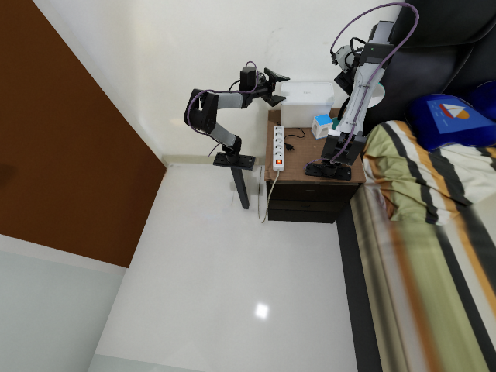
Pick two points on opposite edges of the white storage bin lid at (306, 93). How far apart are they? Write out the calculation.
True span ~ 25.8 cm
Edges: (280, 93), (334, 93)
Span in pixels = 334 - 280 = 54 px
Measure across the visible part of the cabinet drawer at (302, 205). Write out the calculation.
True span ~ 40.3 cm
Edges: (270, 205), (341, 207)
Span in pixels = sqrt((341 - 270)**2 + (207 - 205)**2) = 71 px
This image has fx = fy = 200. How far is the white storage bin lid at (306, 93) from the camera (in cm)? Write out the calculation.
Depth = focal length * true span / span in pixels = 200 * 25.8 / 54 = 95.6 cm
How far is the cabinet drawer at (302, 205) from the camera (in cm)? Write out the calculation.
Depth = focal length * true span / span in pixels = 200 * 40.3 / 71 = 113.5 cm
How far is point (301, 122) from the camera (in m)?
1.050
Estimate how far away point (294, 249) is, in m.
1.286
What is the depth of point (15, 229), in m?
0.748
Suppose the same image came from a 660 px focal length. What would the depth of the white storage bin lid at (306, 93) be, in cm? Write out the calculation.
Depth = focal length * true span / span in pixels = 660 * 25.8 / 54 = 315.3 cm
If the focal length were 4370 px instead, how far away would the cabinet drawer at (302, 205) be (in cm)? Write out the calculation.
Depth = focal length * true span / span in pixels = 4370 * 40.3 / 71 = 2480.4 cm
